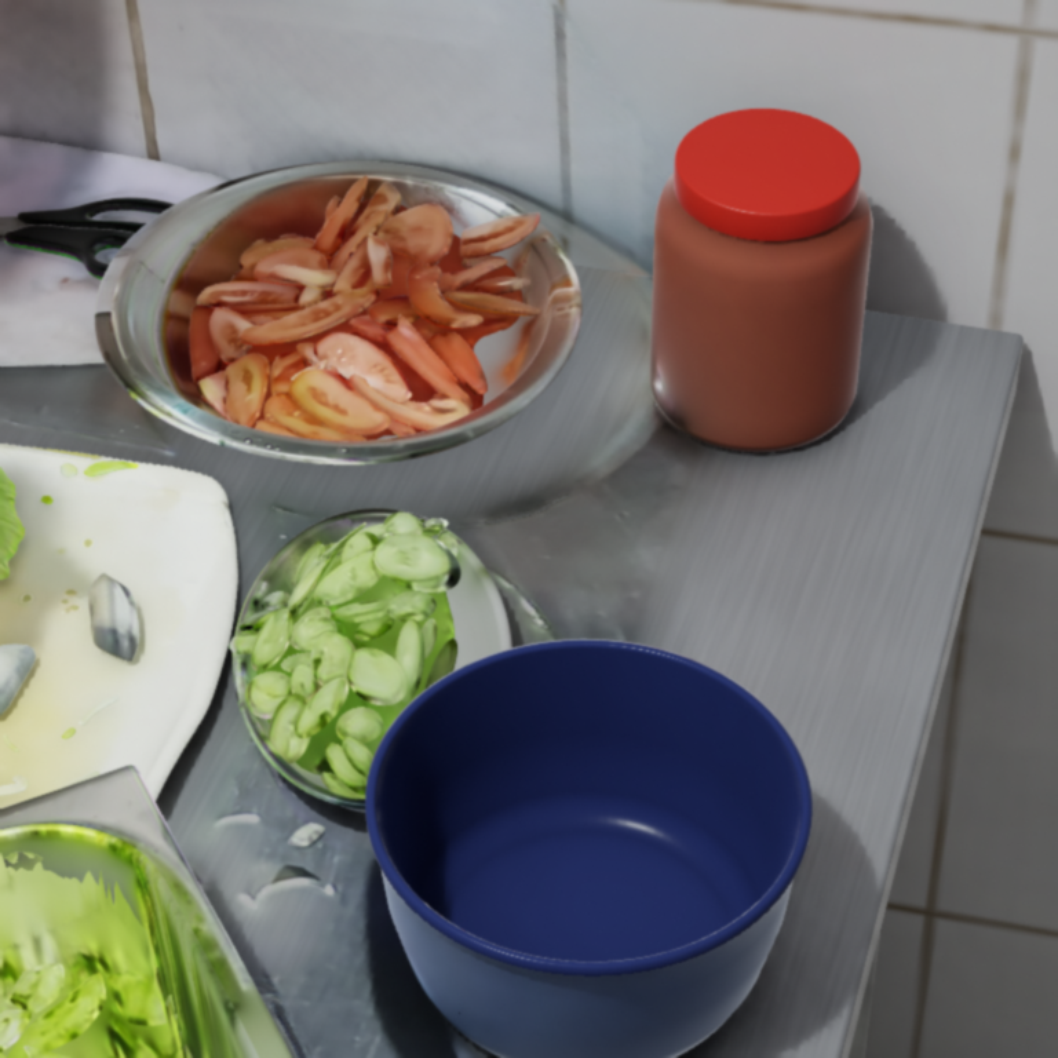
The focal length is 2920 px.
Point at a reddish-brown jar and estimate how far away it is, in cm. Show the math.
Position in the image: (761, 345)
Edge pixels: (651, 309), (863, 320)
Size in pixels = sqrt((863 - 651)**2 + (320 - 309)**2) = 212 px
Physical size ~ 11.3 cm
Distance from the camera = focal length * physical size / size in pixels = 2920 * 11.3 / 212 = 155.6 cm
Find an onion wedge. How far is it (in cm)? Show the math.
Position in the image: (113, 597)
Edge pixels: (91, 619), (137, 614)
Size in pixels = sqrt((137 - 91)**2 + (619 - 614)**2) = 46 px
Physical size ~ 2.3 cm
Distance from the camera = focal length * physical size / size in pixels = 2920 * 2.3 / 46 = 146.0 cm
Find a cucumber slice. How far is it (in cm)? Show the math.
Position in the image: (424, 566)
Edge pixels: (376, 546), (459, 578)
Size in pixels = sqrt((459 - 376)**2 + (578 - 546)**2) = 89 px
Physical size ~ 4.3 cm
Distance from the camera = focal length * physical size / size in pixels = 2920 * 4.3 / 89 = 141.1 cm
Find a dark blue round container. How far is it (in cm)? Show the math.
Position in the image: (553, 814)
Edge pixels: (371, 848), (805, 848)
Size in pixels = 805 - 371 = 434 px
Physical size ~ 18.8 cm
Distance from the camera = focal length * physical size / size in pixels = 2920 * 18.8 / 434 = 126.5 cm
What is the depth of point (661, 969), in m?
1.198
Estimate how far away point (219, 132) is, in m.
1.718
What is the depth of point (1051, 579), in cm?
178.3
